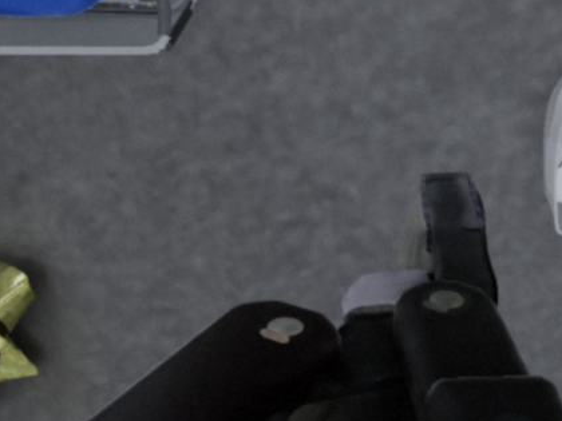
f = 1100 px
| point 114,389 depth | 13.5 in |
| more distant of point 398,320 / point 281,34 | Point 281,34 |
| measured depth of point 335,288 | 12.8 in |
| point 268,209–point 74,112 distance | 2.4 in |
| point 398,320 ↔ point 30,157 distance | 8.4 in |
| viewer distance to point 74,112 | 12.2 in |
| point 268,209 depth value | 12.4 in |
